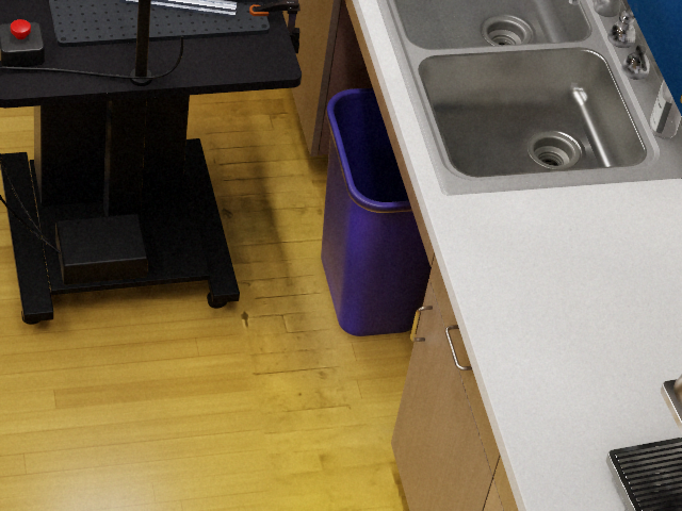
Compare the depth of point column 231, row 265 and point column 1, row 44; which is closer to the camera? Point column 1, row 44.
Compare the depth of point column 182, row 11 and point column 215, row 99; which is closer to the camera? Point column 182, row 11.
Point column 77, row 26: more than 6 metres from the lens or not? No.
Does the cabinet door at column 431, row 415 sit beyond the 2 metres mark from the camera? Yes.
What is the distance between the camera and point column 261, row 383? 4.30 metres.
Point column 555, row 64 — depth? 3.94 metres.
